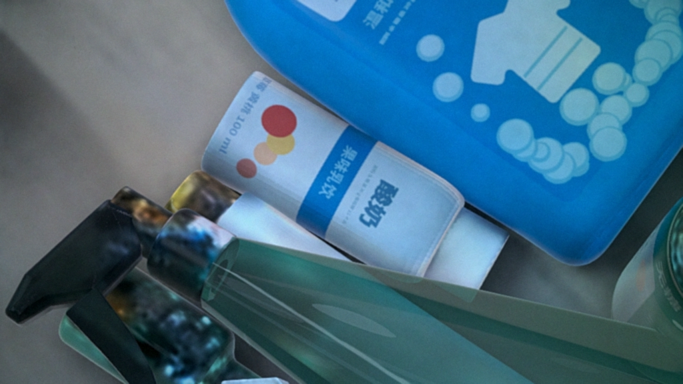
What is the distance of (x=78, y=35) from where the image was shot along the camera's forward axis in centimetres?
109.1

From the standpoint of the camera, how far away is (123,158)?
108.1 centimetres

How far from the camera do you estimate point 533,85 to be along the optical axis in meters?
1.03

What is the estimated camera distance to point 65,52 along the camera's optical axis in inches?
42.88

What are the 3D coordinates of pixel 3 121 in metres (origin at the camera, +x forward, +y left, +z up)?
(1.083, 0.146, 0.031)

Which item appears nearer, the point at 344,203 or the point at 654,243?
the point at 654,243

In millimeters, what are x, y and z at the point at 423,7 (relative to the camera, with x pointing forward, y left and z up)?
(1033, -34, 76)

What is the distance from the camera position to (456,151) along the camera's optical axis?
1028 millimetres

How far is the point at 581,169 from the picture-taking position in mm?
1020

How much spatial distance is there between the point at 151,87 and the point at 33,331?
11.7 cm

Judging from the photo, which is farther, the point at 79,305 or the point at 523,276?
the point at 523,276

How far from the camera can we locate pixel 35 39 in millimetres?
1090

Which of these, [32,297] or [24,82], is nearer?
[32,297]

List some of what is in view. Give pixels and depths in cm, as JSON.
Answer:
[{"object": "white bottle", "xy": [264, 151], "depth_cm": 103.4}]

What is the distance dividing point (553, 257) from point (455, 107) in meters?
0.08

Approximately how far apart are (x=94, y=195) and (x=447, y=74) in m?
0.17

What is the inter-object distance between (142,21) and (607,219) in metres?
0.22

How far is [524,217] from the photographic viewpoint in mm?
1032
